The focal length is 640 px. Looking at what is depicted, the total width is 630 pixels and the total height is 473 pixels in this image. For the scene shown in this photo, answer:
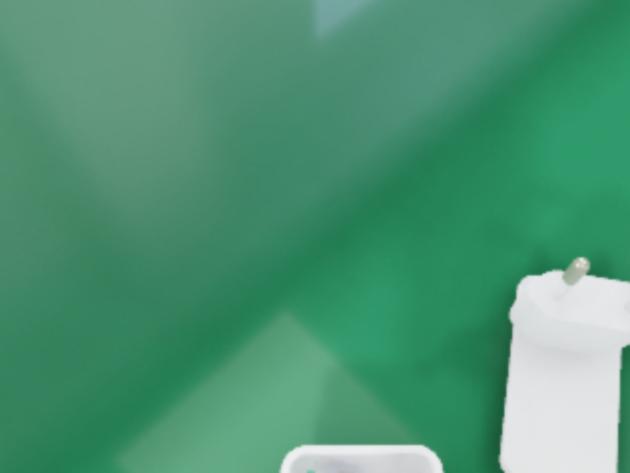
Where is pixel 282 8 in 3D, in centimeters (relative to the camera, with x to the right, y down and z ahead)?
(-1.1, -8.1, 24.6)

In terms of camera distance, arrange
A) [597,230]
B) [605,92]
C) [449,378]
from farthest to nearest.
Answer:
[605,92] → [597,230] → [449,378]

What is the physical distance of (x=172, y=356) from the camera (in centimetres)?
18.5

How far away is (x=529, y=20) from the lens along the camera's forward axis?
23.9 centimetres

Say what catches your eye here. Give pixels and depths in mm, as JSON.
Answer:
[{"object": "white plug", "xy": [547, 352], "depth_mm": 173}]

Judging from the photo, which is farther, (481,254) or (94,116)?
(94,116)

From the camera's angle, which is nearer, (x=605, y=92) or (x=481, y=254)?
(x=481, y=254)

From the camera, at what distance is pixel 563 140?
0.214m

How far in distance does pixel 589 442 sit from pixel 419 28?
0.153 m

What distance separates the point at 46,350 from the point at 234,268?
5.9 cm

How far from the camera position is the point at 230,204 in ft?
0.682

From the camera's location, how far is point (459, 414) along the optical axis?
17.3 centimetres

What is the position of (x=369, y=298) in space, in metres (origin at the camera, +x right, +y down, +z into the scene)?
(0.017, 0.019, 0.190)

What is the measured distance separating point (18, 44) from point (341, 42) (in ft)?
0.373

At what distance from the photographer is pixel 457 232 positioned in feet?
0.655

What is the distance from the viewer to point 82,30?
244mm

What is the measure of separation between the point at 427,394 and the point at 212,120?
4.55 inches

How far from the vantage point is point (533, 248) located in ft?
0.643
